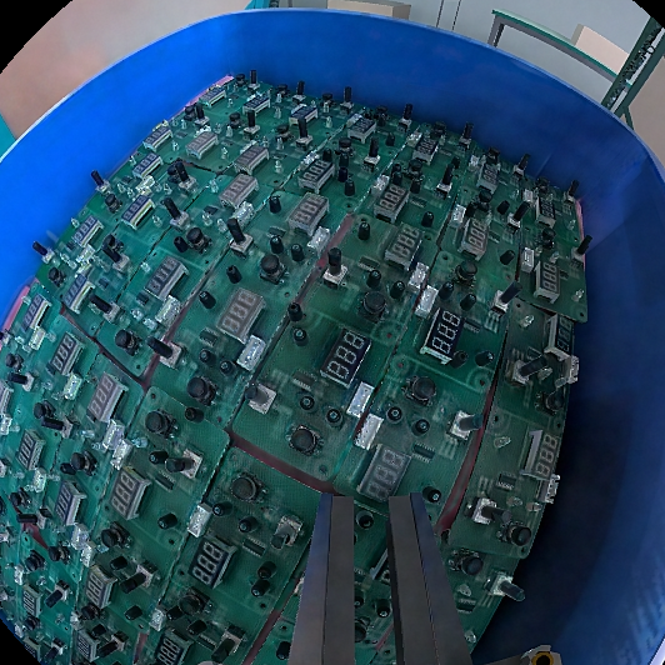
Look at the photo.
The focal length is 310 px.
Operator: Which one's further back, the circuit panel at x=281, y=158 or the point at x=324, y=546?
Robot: The circuit panel at x=281, y=158.
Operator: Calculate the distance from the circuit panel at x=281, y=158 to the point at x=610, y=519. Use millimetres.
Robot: Around 282 mm.
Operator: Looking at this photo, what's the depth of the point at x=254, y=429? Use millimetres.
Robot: Around 132 mm.
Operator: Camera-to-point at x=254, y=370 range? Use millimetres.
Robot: Around 141 mm.
